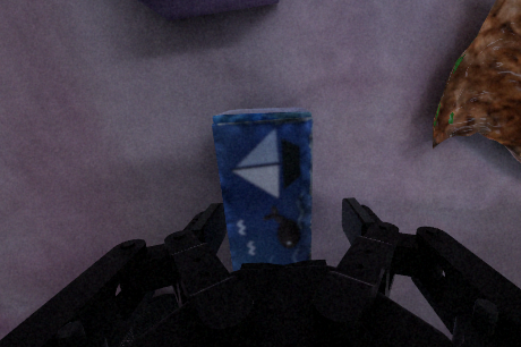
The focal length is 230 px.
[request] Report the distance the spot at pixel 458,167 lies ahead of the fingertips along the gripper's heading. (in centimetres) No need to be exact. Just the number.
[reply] 3
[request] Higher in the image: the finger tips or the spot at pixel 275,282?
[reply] the finger tips
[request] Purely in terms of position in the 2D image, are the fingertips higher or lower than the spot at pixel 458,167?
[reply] lower
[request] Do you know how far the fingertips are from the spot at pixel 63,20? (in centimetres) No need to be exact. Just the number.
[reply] 18
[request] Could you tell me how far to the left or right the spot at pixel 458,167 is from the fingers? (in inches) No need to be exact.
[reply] 6 right
